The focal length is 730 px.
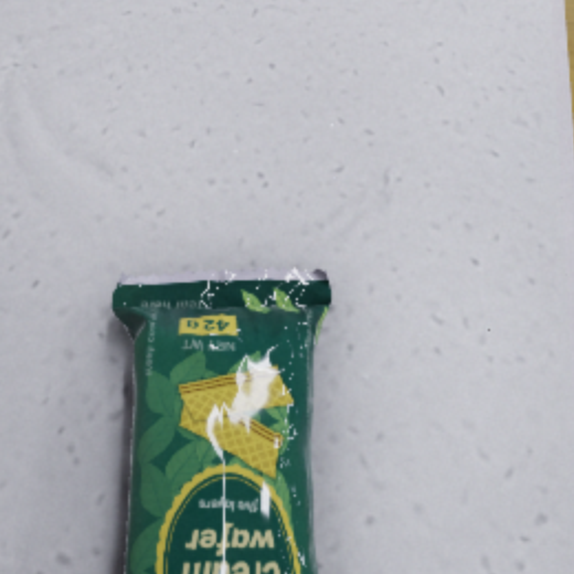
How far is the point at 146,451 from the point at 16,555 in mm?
43

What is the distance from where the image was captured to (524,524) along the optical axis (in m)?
0.175

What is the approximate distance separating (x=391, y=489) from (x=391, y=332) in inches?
1.52

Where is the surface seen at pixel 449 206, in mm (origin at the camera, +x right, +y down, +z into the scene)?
(46, -24, 209)

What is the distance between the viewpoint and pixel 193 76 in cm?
22.6

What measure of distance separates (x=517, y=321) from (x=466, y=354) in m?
0.017

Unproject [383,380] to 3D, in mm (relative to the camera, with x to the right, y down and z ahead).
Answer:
(23, 22, 187)

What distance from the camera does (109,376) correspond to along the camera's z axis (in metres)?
0.184

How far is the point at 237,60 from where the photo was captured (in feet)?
0.753

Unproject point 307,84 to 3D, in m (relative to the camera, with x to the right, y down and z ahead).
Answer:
(0.006, -0.065, 0.226)

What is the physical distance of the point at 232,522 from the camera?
0.148 m

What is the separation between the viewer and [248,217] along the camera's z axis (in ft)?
0.673

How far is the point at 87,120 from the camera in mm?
217

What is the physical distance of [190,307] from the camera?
180 mm

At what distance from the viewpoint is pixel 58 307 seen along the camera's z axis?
191 mm
